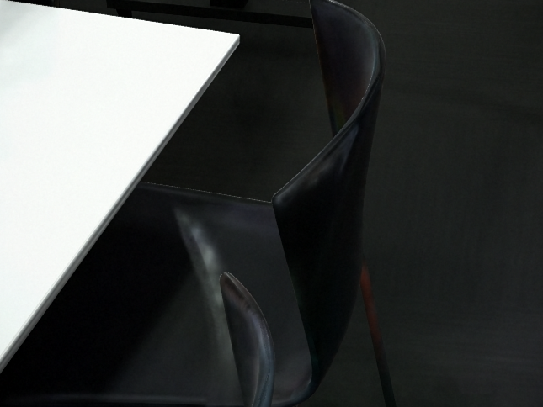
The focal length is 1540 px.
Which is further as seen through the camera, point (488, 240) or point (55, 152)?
point (488, 240)

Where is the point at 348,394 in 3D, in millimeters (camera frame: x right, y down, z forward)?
(126, 310, 2494)

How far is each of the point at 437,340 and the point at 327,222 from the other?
0.966m

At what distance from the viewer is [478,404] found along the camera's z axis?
97.10 inches

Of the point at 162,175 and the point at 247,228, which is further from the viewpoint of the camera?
the point at 162,175

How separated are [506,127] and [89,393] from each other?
1577mm

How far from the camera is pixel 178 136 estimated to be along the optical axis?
316.2cm

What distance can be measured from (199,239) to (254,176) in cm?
97.6

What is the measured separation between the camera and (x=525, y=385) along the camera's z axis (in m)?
2.502

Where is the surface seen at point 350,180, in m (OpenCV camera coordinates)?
(0.088, -0.026, 1.707)

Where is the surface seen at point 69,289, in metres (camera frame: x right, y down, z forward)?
(-0.258, 0.110, 1.971)

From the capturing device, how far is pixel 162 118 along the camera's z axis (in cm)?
182.8

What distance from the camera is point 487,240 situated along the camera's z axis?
9.306ft

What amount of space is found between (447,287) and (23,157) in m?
1.149

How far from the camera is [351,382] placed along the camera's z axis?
2519 millimetres

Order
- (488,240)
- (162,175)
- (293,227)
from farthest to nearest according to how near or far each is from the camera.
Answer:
1. (162,175)
2. (488,240)
3. (293,227)

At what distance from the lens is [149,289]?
6.473 ft

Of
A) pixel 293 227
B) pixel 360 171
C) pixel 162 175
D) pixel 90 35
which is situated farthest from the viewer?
pixel 162 175

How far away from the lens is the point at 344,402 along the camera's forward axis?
8.132 feet

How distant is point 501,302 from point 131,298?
0.933 metres

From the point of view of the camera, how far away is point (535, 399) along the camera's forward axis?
8.114 ft

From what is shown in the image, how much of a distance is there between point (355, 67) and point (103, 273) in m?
0.426

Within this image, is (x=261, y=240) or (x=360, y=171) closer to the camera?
(x=360, y=171)
